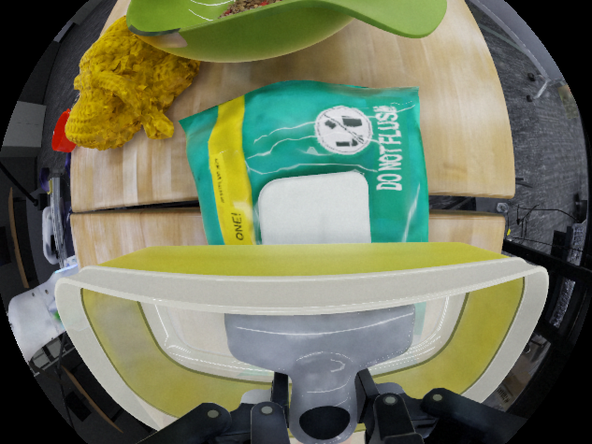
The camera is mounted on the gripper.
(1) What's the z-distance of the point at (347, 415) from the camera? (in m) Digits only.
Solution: 0.060
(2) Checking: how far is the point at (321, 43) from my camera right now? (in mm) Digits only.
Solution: 133
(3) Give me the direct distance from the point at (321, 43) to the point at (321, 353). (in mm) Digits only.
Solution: 215
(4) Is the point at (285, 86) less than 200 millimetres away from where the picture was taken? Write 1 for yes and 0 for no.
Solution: 1
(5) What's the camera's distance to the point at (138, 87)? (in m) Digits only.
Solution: 0.117
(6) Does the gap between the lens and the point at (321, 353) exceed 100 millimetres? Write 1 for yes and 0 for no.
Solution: 0
